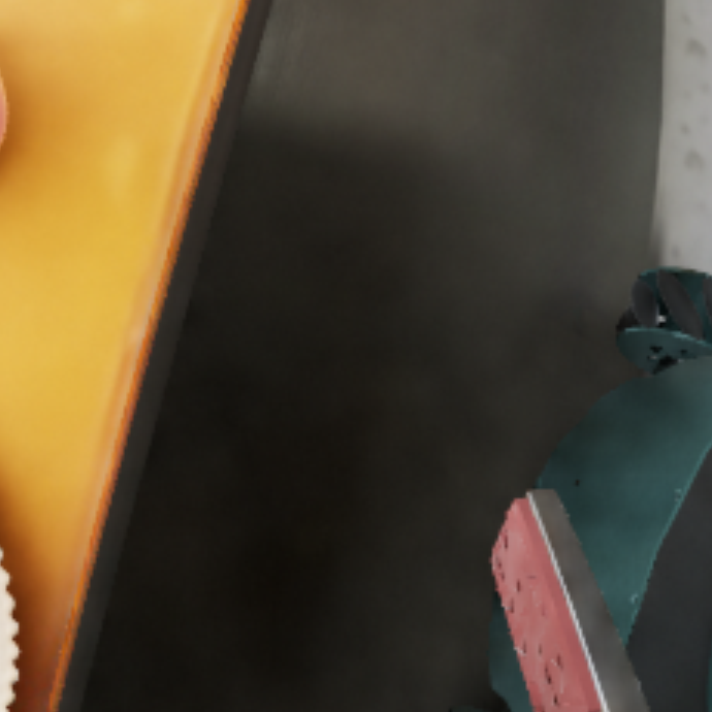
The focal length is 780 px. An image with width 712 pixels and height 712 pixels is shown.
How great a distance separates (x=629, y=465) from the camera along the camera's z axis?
20.40 inches

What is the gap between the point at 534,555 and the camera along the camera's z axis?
4.49 inches

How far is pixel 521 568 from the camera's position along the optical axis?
11.7 centimetres

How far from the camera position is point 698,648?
436 millimetres

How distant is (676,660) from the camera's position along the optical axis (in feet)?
1.418

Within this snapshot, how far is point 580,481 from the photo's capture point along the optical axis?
577 mm
